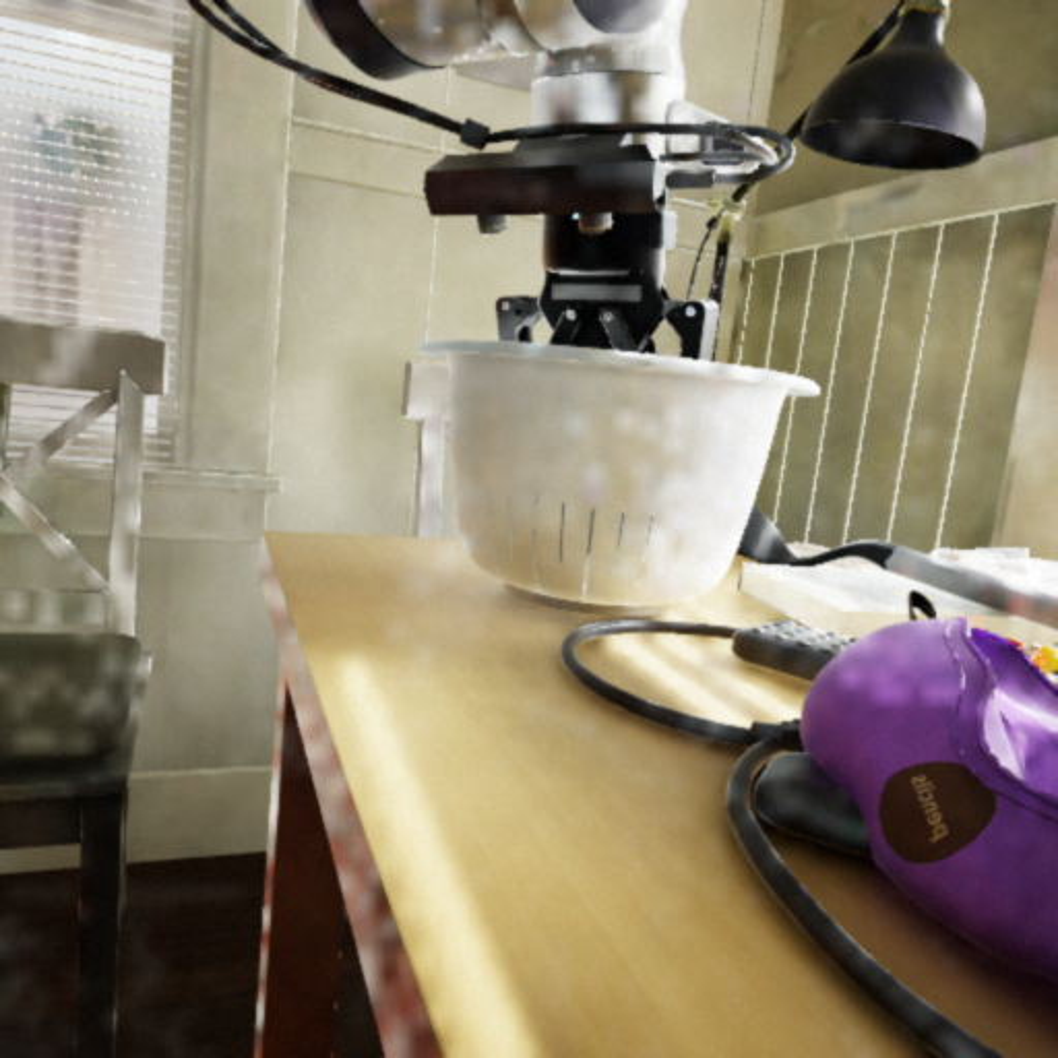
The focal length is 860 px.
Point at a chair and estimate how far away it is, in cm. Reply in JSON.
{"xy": [29, 354], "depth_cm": 119.9}
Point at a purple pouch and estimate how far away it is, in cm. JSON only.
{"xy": [883, 726], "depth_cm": 28.4}
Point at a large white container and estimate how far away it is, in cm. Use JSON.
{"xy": [643, 416], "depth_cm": 47.7}
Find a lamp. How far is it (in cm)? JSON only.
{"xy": [924, 106], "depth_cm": 99.4}
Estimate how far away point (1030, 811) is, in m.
0.230
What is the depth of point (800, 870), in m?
0.261
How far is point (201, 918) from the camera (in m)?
1.364
